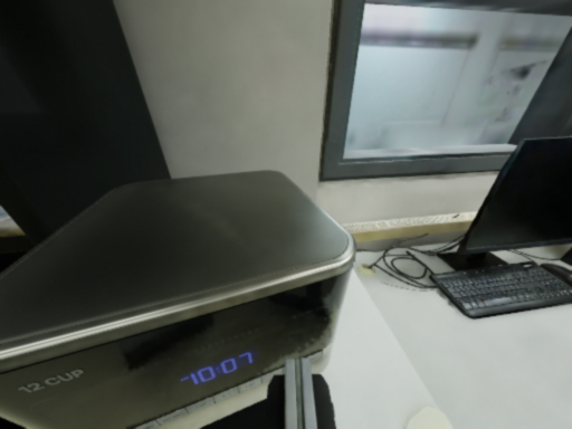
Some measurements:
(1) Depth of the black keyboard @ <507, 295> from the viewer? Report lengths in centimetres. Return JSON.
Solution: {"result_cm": 62}
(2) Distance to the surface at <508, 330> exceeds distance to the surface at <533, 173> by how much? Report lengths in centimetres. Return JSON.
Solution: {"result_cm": 9}
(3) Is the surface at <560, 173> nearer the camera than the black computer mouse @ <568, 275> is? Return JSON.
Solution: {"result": true}
